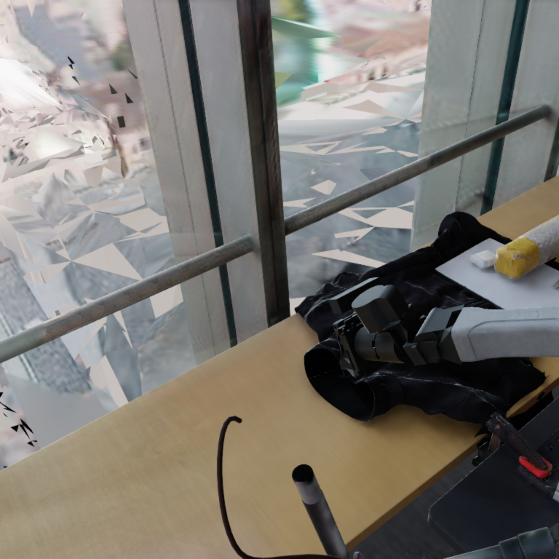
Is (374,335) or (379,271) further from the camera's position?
(379,271)

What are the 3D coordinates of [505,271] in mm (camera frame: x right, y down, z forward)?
(493, -18, 1277)

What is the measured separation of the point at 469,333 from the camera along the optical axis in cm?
78.2

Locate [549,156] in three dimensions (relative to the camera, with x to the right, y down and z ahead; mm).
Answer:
(786, -358, 1707)

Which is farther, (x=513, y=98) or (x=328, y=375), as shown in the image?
(x=513, y=98)

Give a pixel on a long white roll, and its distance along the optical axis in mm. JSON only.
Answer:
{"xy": [546, 234], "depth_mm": 1304}

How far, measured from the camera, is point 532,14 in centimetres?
157.9

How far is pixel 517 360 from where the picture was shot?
1080mm

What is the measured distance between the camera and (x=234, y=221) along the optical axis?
123.0 cm

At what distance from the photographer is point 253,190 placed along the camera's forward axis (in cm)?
110.3

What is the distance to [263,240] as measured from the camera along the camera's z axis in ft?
3.85

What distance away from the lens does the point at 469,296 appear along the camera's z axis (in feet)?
4.18

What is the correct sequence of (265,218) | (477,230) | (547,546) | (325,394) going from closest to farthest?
(547,546) → (325,394) → (265,218) → (477,230)

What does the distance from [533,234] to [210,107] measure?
0.76m

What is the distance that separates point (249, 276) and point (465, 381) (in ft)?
1.62

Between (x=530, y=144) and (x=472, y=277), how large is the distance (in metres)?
0.68

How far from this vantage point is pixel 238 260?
4.242 ft

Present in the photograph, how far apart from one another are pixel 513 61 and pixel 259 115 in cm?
101.6
